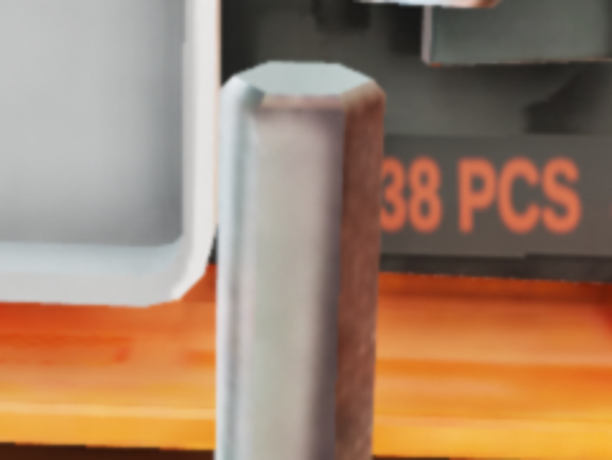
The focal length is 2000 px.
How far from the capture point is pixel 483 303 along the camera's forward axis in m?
0.11

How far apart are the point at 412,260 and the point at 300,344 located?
0.05 meters

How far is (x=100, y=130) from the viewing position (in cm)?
9.9

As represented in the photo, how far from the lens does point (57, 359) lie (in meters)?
0.10

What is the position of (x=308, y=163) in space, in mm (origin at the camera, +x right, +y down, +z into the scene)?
(0, -2, 53)

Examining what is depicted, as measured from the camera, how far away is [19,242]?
0.326 ft

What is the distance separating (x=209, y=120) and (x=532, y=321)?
27mm

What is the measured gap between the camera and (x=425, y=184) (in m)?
0.11

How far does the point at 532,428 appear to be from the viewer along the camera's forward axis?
3.66 inches

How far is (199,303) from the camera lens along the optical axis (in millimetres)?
110

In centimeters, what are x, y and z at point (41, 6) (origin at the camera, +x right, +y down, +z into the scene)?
(-1.3, -1.1, 9.8)

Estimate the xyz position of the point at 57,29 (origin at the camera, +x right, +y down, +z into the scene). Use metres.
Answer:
(-0.012, -0.010, 0.098)

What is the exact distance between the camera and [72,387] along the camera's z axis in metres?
0.10

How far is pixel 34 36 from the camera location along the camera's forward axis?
9.8 cm
